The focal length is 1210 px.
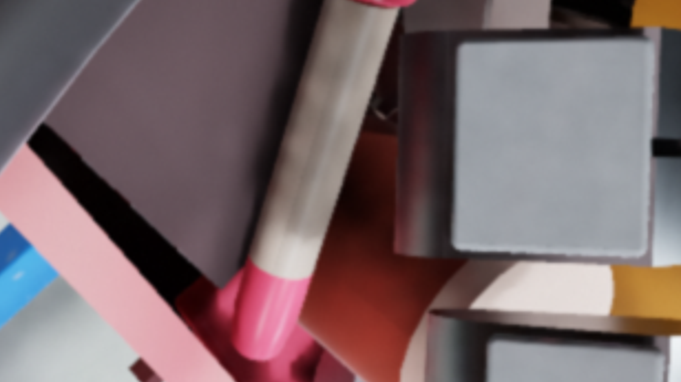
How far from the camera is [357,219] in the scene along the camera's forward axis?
208 mm

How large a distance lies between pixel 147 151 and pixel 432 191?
0.158ft

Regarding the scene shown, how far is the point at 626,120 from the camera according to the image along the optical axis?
14.7 centimetres

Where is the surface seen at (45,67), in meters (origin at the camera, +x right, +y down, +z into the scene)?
(-0.031, -0.013, 0.124)

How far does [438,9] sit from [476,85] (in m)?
0.067

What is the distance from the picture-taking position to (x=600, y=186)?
0.485 ft

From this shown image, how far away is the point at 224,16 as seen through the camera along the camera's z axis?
0.584ft

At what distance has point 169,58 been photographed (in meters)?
0.175

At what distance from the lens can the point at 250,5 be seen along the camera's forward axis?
0.180 meters

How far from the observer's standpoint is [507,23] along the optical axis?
210 millimetres

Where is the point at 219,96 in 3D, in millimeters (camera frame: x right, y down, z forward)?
(-19, -15, 184)

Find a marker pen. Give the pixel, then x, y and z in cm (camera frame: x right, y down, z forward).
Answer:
(323,93), at (-0.3, -1.5, 18.5)

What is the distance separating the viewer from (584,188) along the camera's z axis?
0.486ft
